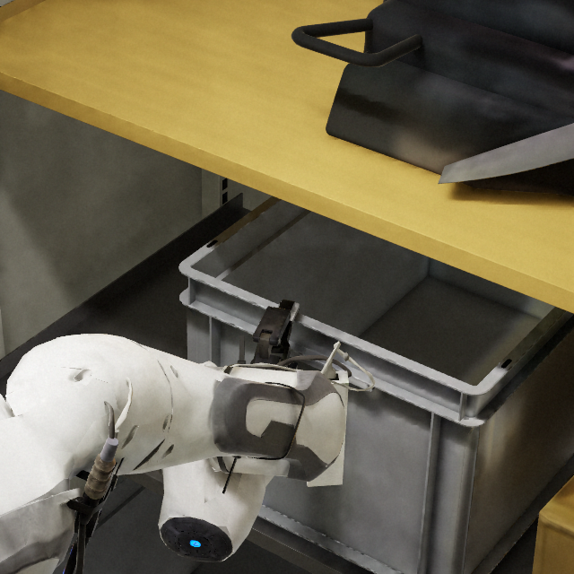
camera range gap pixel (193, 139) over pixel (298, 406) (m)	0.31
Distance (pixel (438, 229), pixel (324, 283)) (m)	0.55
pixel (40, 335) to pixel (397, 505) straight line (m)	0.64
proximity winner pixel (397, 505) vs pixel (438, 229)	pixel (438, 229)
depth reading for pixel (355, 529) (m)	1.90
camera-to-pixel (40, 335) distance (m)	2.24
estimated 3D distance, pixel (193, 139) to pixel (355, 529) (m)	0.50
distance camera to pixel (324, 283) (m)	2.14
